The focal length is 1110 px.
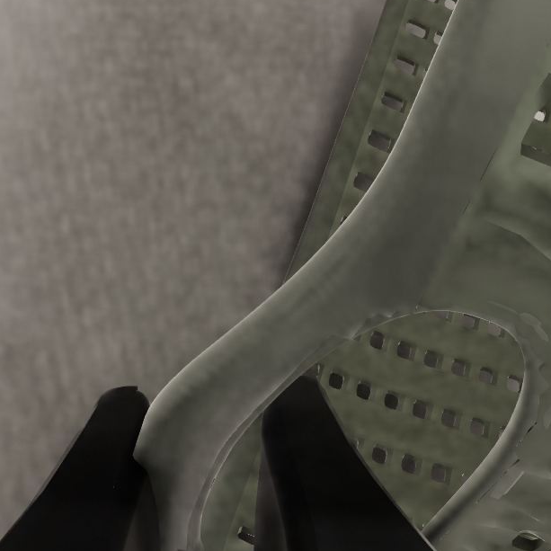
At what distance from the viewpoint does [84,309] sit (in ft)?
0.57

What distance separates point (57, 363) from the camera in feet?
0.55

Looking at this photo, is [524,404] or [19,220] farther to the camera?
[19,220]

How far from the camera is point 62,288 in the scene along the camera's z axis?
172mm

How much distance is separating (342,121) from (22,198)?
3.44 inches

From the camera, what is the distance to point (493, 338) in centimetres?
20.6

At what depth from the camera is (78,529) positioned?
0.09m

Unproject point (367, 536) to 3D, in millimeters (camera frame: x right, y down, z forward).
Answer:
(7, 20, 87)

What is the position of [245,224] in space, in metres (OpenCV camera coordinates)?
(-0.006, -0.010, 0.206)

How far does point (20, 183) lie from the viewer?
0.17 meters

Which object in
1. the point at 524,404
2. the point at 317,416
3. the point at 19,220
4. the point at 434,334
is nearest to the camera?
the point at 524,404

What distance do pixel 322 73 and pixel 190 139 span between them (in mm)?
48

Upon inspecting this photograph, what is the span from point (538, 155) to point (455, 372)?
0.558 feet

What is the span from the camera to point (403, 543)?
0.281 ft

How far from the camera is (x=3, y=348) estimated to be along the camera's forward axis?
161mm

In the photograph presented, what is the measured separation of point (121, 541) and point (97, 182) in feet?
0.34

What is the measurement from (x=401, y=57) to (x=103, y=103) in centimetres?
7.7

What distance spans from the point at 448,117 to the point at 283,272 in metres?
0.15

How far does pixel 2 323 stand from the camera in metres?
0.16

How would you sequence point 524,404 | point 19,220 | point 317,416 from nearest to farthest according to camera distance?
point 524,404, point 317,416, point 19,220

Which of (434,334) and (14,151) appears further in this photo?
(434,334)

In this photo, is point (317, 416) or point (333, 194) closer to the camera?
point (317, 416)

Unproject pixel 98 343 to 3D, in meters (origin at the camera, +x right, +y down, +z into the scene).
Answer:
(-0.028, 0.011, 0.173)
